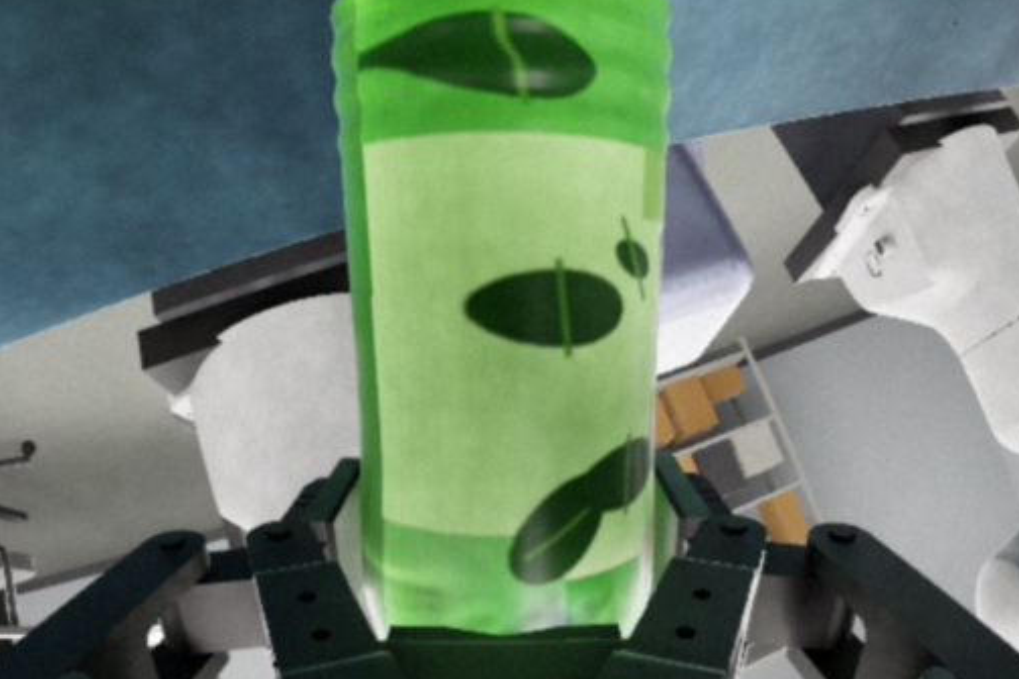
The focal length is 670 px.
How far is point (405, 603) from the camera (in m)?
0.118
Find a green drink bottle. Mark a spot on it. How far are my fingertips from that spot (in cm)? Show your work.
Where the fingertips would meet: pixel (507, 499), depth ≈ 15.2 cm
Green drink bottle: pixel (546, 146), depth ≈ 9.5 cm
Forward = object depth − fingertip depth = 9.5 − 15.2 = -5.7 cm
Right of the fingertips ≈ 0.4 cm
Down from the fingertips ≈ -6.3 cm
Total distance = √(forward² + right² + down²) = √((-5.7)² + 0.4² + (-6.3)²) = 8.5 cm
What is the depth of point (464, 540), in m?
0.110
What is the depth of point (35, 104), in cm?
18.1
